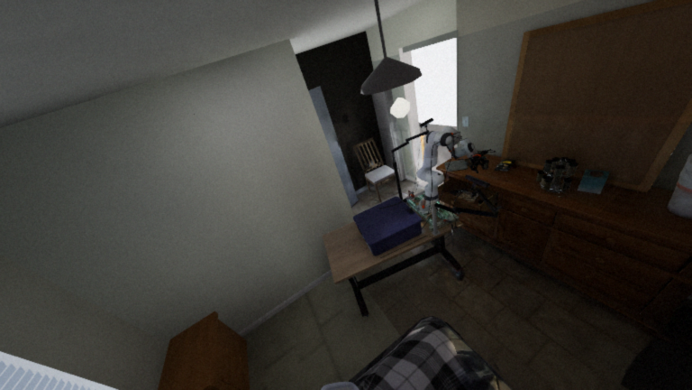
[request] What's the length of the vector from the wooden furniture at (624, 267) to the dark storage box at (396, 226) (m)? Tell me briefly.
[reply] My estimate is 1.5 m.
[request] How far from the camera would you say the wooden cabinet at (508, 229) is (m)? Tell me briefly.
[reply] Looks like 2.0 m.
[request] I want to know how far the wooden furniture at (624, 267) is from the camera. Report lengths in m. Tell me briefly.
[reply] 1.4 m.
